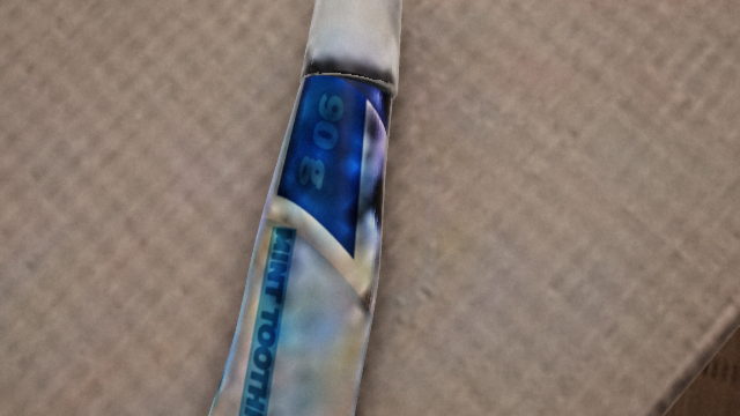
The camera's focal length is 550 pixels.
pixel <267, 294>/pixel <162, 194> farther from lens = pixel <162, 194>
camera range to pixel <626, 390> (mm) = 189
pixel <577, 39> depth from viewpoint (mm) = 207
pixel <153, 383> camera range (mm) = 192
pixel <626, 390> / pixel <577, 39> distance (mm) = 128
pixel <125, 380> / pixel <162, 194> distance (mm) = 67
